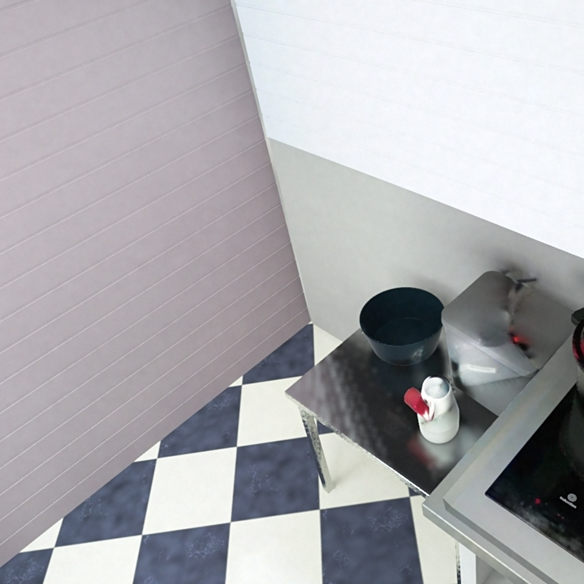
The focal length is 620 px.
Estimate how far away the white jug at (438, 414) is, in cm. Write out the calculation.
Real span ≈ 18.3 cm
Edge pixels: (423, 383), (451, 438)
Span in the image = √((451 - 423)² + (438 - 383)²) = 62 px
Depth = focal length × real span / span in the image = 620 × 18.3 / 62 = 183.0 cm
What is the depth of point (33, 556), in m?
2.308
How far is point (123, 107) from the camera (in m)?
1.969
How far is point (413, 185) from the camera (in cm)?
193.7
